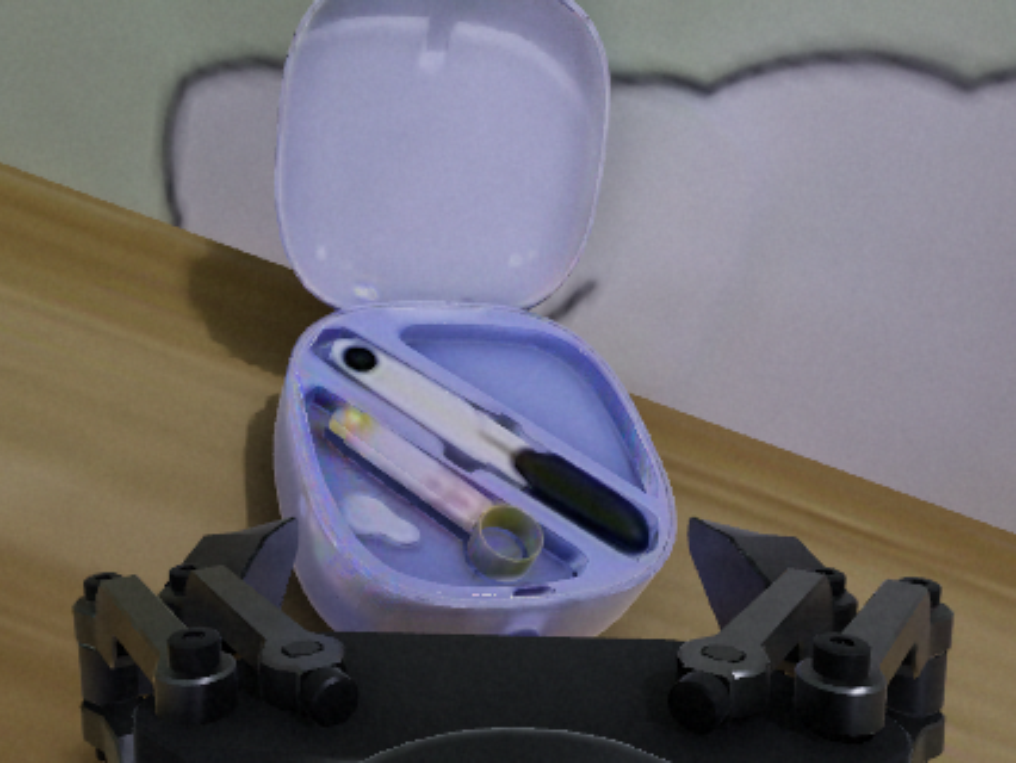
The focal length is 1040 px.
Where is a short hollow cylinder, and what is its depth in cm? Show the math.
Location: (492, 568)
Endpoints: (489, 577), (522, 510)
Size in the image = sqrt((522 - 489)^2 + (577 - 510)^2) = 75 px
True size ≈ 2.2 cm
Depth = focal length * true size / size in the image = 1040 * 2.2 / 75 = 30.5 cm
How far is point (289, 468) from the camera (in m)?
0.311
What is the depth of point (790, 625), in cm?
14.0
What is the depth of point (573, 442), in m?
0.344
